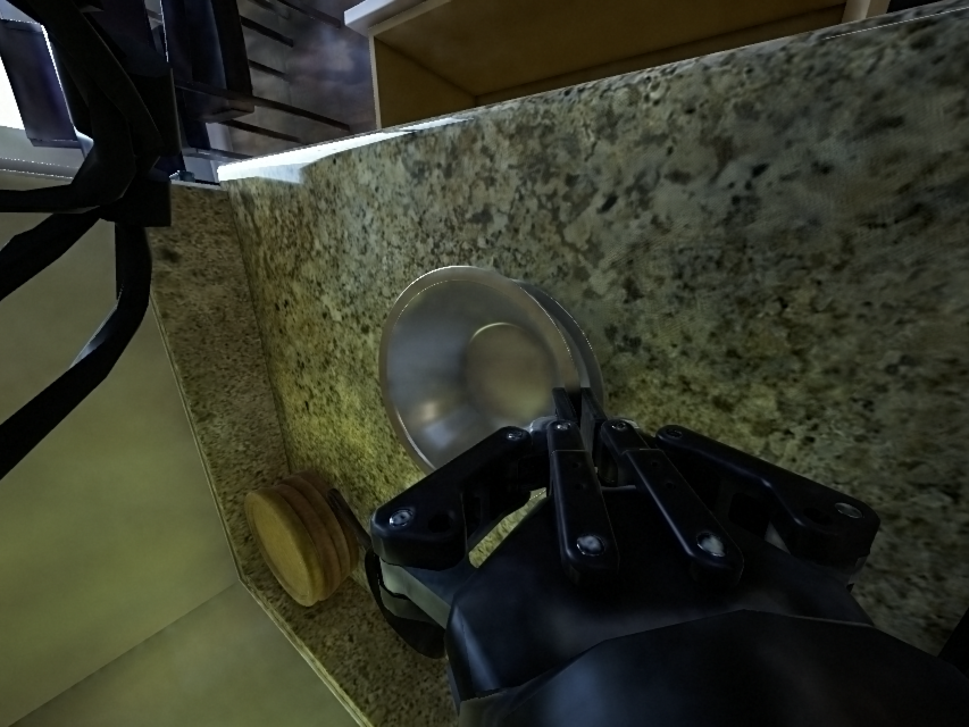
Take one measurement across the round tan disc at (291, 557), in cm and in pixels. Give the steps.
Actual size ≈ 18.0 cm
Endpoints: (257, 489), (314, 603)
Size in the image = √((314 - 257)² + (603 - 489)²) = 127 px
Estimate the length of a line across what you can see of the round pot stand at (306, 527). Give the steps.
Actual size ≈ 16.9 cm
Endpoints: (288, 485), (334, 590)
Size in the image = √((334 - 288)² + (590 - 485)²) = 115 px
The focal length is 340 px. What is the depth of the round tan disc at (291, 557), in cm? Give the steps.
Depth = focal length × actual size / size in the image = 340 × 18.0 / 127 = 48.2 cm
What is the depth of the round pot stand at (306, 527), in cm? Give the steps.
Depth = focal length × actual size / size in the image = 340 × 16.9 / 115 = 50.0 cm
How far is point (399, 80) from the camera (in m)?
0.57
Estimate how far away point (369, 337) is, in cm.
37.3
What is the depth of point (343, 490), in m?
0.51
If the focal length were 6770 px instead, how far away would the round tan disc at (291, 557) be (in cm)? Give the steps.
Depth = focal length × actual size / size in the image = 6770 × 18.0 / 127 = 959.5 cm
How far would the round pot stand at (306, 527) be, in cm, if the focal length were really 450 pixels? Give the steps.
Depth = focal length × actual size / size in the image = 450 × 16.9 / 115 = 66.1 cm
